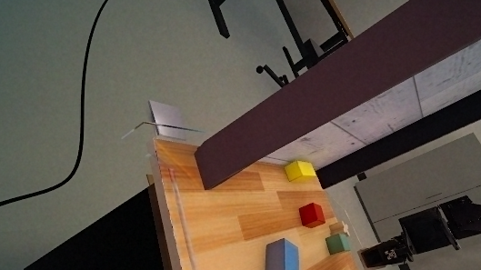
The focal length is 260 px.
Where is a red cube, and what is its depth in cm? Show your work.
Position in the image: (312, 221)
Endpoints: (308, 204), (315, 227)
Span in pixels = √((315 - 308)² + (227 - 204)²) = 24 px
Physical span ≈ 3.9 cm
Depth = focal length × physical span / span in pixels = 260 × 3.9 / 24 = 42.2 cm
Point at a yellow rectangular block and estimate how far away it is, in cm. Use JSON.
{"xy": [300, 170], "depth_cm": 43.7}
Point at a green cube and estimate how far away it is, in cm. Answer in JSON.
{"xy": [335, 247], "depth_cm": 44.4}
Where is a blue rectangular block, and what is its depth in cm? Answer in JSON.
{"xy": [287, 258], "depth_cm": 29.3}
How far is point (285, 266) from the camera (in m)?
0.284
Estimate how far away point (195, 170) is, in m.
0.281
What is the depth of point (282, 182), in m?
0.428
